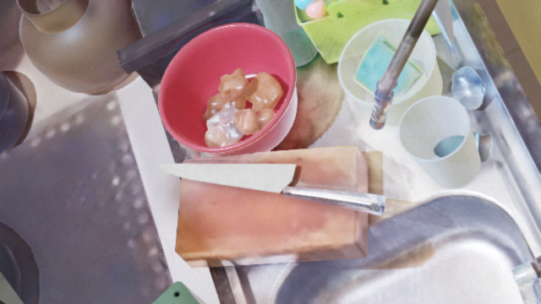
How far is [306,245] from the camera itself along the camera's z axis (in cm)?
167.8

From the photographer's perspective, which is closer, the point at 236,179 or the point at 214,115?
the point at 236,179

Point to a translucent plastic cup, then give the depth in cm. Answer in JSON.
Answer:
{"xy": [461, 165], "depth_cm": 164.5}

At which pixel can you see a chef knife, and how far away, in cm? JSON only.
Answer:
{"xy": [246, 174], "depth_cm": 174.2}

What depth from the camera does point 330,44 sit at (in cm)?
181.1

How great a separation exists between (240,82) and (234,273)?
271 mm

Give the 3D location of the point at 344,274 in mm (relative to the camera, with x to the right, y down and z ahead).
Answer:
(100, 166, 1795)

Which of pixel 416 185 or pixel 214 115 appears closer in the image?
pixel 416 185

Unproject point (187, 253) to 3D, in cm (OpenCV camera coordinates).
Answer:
(-10.8, 13.2, 172.1)

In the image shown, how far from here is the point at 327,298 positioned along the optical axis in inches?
70.87

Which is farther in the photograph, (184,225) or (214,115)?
(214,115)

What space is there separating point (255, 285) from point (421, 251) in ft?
0.760

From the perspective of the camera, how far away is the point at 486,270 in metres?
1.749

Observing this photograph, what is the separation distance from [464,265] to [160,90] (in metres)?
0.476

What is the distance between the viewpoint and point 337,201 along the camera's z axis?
66.23 inches

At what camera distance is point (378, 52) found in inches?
68.40

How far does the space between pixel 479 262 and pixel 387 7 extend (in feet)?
1.180

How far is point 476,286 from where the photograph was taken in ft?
5.725

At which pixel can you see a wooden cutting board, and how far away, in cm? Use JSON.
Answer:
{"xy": [292, 223], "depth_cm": 169.7}

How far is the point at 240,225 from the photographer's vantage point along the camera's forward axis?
1.716 meters
